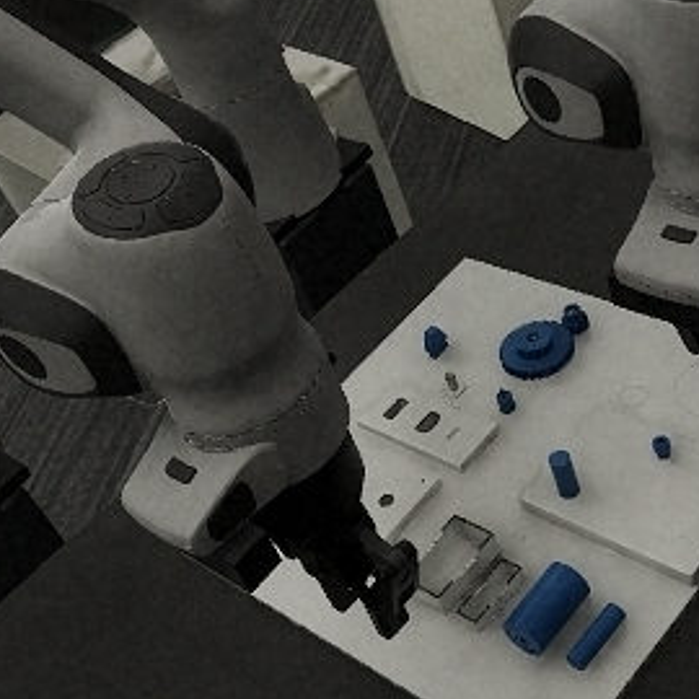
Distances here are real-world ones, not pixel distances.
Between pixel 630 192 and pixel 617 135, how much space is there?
1.543ft

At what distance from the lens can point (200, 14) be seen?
121.2 centimetres

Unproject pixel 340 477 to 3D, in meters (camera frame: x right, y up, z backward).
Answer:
(-0.005, -0.070, -0.706)

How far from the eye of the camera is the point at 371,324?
47.02 inches

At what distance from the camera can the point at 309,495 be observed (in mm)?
697

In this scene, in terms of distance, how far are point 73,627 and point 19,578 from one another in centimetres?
19.2

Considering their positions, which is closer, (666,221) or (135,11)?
(666,221)

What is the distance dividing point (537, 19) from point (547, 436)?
1.194ft

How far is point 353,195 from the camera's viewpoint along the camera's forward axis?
138.5 centimetres

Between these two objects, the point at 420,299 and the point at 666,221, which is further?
the point at 420,299

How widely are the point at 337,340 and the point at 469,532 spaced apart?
29.4 cm

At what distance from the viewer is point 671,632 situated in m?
0.858

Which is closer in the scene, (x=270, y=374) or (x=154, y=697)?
(x=270, y=374)

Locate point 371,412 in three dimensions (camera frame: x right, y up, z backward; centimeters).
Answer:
(1.8, -5.3, -108.7)

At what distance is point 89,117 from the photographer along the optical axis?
0.720 m

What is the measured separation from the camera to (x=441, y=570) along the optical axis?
949mm

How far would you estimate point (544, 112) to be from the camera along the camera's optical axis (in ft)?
2.583
